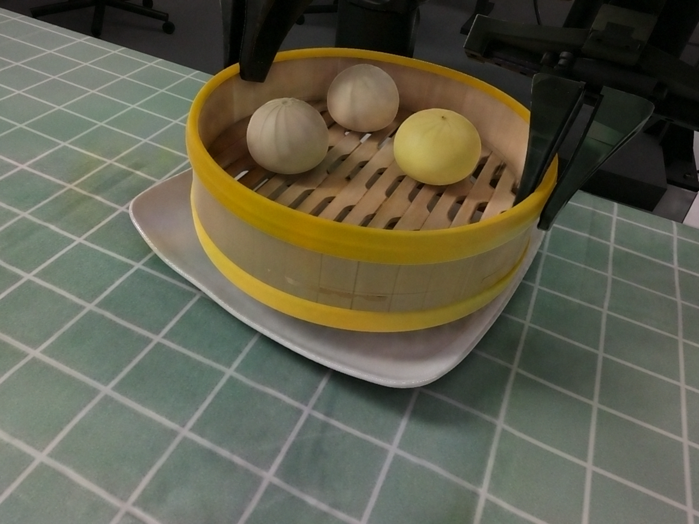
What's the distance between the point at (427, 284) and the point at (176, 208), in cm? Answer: 18.9
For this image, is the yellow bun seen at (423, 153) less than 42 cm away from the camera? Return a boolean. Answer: True
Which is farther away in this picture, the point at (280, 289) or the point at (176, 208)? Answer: point at (176, 208)
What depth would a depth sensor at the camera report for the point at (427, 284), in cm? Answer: 24.4
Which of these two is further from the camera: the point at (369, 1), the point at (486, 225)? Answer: point at (369, 1)
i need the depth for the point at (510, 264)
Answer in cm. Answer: 27.9
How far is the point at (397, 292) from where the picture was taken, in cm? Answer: 24.3
